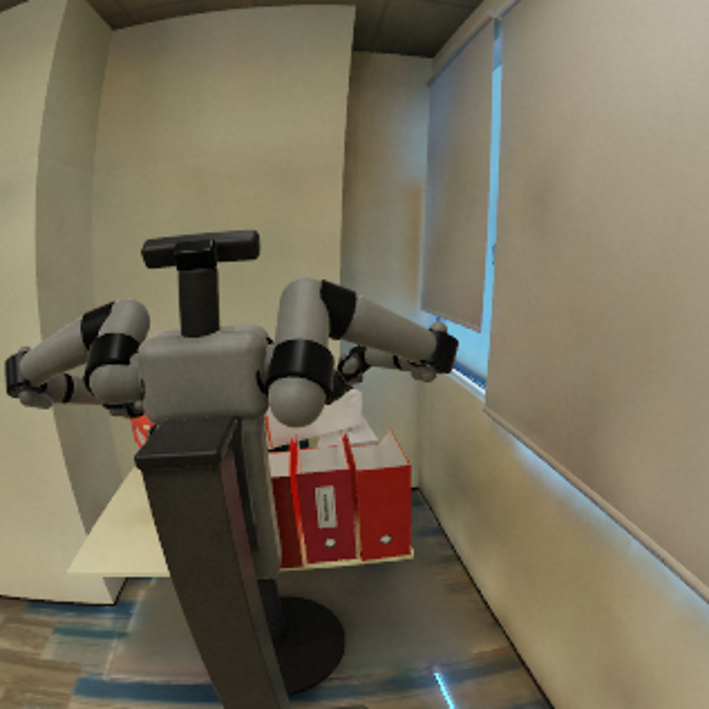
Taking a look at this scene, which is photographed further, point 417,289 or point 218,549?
point 417,289

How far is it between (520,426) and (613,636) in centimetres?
73.2

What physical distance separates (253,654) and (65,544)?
1632mm

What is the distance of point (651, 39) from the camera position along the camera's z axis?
26.86 inches

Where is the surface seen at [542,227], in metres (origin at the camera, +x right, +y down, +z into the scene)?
(0.537, -0.396, 1.234)

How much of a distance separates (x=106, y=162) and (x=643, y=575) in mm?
2561

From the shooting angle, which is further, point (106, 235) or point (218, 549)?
point (106, 235)

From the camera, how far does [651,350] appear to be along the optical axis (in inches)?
30.95

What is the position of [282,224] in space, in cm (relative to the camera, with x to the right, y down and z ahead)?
(-32.7, -57.4, 195.3)

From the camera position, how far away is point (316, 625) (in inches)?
64.52

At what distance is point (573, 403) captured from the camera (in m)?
1.083

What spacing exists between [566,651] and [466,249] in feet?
5.100

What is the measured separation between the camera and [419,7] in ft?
5.663

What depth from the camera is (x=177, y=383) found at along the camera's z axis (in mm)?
618

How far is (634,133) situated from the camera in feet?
2.613

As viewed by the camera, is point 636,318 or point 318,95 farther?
point 318,95

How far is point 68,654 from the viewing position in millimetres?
1397
